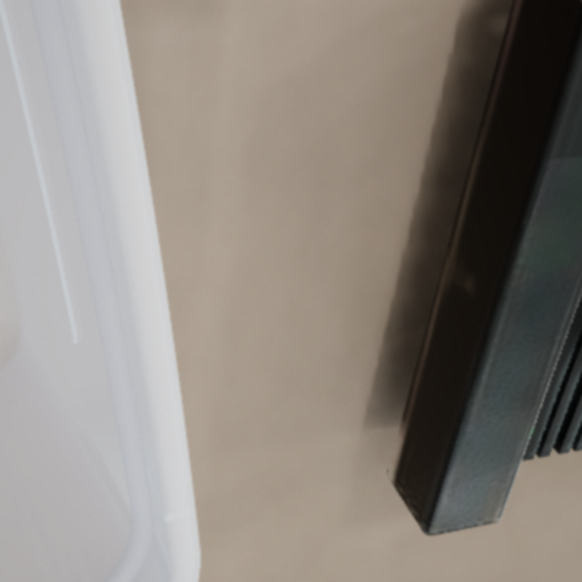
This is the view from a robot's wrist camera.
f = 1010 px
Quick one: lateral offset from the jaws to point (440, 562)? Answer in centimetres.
About 7.6 centimetres to the right.

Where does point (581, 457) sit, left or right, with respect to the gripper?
I'd say right.

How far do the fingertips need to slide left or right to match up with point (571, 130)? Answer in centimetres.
From here, 7.2 centimetres to the right.

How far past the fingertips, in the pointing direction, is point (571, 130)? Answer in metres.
Something like 0.142 metres.

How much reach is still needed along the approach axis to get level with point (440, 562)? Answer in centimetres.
Approximately 19.8 centimetres.

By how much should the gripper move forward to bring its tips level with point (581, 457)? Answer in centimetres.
Roughly 21.8 centimetres ahead of the tips.

